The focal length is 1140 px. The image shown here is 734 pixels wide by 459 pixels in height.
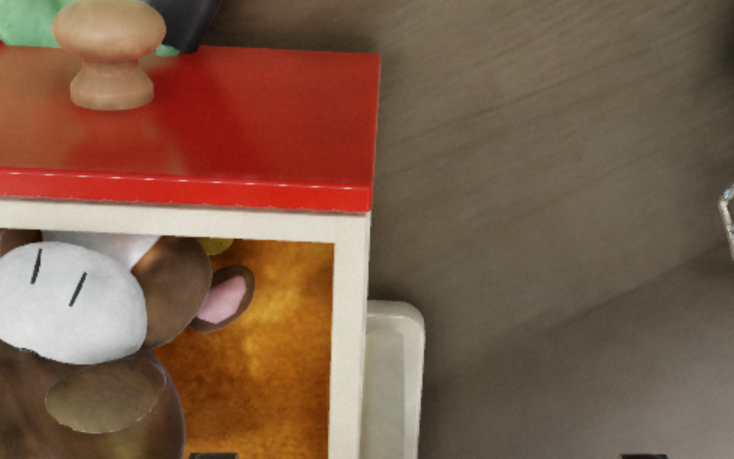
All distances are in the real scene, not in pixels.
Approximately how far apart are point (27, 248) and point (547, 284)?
0.160 metres

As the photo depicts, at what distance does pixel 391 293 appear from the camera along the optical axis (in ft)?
1.070

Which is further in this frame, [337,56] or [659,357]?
[659,357]

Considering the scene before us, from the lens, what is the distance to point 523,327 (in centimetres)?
33.0

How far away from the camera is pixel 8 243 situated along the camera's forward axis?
225 millimetres

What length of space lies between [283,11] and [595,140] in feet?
0.295

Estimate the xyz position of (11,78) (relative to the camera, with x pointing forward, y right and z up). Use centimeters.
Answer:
(25.6, -7.9, 3.4)

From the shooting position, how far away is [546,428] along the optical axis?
344 millimetres

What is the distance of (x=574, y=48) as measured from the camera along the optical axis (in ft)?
0.966

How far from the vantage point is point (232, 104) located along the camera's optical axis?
0.246 metres

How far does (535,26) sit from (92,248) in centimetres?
13.3

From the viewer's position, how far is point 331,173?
21.2 centimetres

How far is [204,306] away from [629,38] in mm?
135

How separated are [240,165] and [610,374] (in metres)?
0.164

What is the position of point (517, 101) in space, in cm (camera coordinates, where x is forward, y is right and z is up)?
(30.1, 4.0, 3.4)

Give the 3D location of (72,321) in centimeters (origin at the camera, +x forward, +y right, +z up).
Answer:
(20.6, -5.2, -1.6)

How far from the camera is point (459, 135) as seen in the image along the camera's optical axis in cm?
30.6

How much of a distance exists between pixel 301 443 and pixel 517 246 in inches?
3.69

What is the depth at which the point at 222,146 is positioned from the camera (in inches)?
8.75
